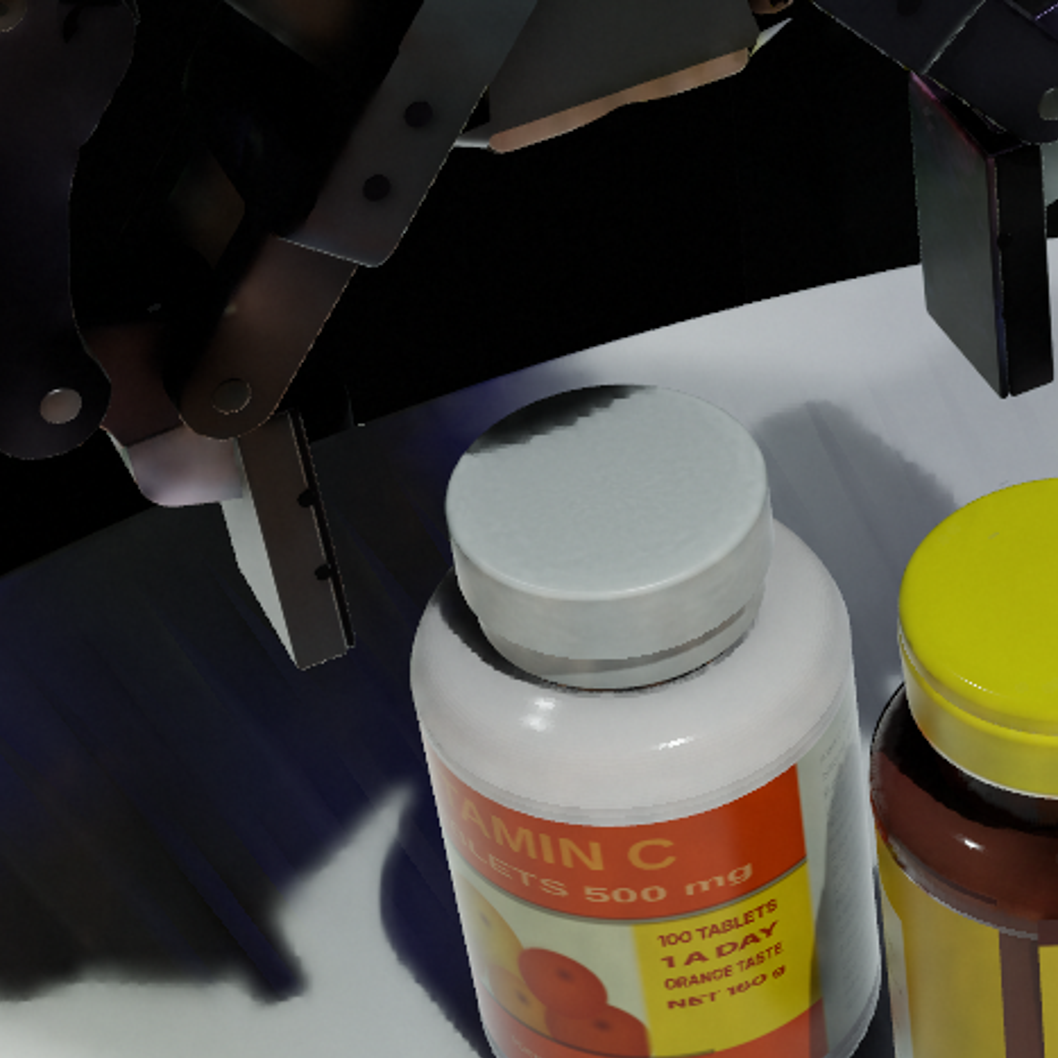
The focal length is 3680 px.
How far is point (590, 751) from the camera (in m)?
0.45
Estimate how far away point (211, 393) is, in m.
0.39
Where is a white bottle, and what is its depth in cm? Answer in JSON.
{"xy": [628, 837], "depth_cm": 45.4}
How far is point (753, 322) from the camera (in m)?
0.62
